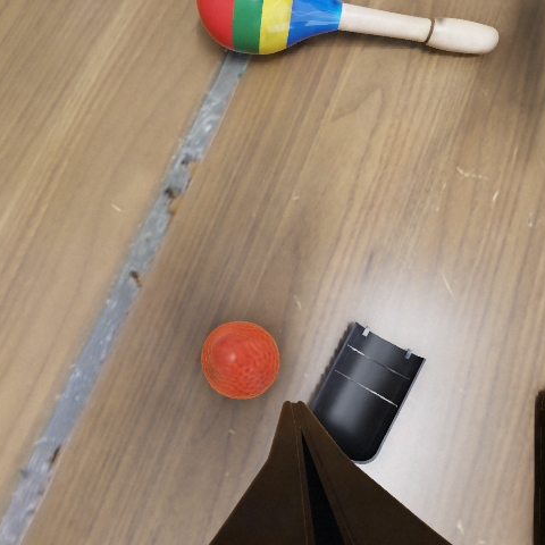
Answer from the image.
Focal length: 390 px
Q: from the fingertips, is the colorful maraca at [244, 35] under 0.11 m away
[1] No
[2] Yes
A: 1
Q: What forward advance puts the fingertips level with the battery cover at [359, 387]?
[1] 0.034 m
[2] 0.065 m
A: 2
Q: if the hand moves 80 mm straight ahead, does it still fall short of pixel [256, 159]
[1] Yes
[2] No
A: 1
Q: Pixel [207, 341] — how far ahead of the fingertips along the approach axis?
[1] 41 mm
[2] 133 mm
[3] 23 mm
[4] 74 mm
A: 4
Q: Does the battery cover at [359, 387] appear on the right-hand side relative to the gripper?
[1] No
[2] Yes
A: 2
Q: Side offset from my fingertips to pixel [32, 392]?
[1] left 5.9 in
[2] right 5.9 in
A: 1
